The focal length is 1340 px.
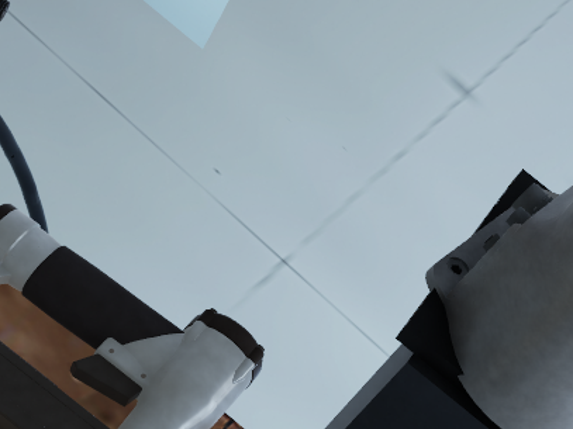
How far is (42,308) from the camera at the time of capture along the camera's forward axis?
736 mm

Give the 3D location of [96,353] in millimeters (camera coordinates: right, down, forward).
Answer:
(-103, 76, 725)

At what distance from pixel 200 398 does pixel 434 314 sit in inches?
8.27

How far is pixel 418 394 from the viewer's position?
33.84 inches

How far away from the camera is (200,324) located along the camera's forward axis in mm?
739

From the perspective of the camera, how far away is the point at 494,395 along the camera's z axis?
0.83m

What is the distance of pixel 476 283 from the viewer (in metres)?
0.85

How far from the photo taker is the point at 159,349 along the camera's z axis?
728 mm

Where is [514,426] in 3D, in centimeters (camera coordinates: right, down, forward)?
(14.2, 13.2, 83.3)

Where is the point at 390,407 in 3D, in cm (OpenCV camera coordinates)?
(6.9, 12.7, 87.9)

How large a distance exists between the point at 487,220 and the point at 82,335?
33.3 centimetres

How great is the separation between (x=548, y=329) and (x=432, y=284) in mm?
105

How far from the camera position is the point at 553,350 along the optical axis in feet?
2.62

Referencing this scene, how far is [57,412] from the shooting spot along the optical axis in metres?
0.69

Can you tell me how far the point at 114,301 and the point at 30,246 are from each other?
0.06m

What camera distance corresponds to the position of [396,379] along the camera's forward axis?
86.2 centimetres
